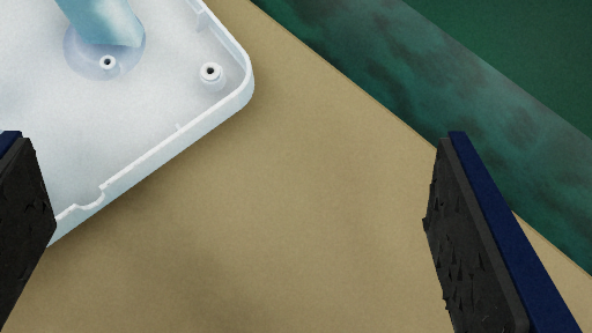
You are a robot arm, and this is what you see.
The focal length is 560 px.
In this image, the depth of point (182, 87) is roughly 0.199 m.
The distance from the camera to point (19, 293) is 0.113 m.
Out of point (561, 232) and point (533, 2), closest to the camera is point (561, 232).
Checking point (45, 123) against point (544, 308), the farther from the camera turns out to be point (45, 123).
Point (479, 316) appears at a camera distance of 0.092 m.
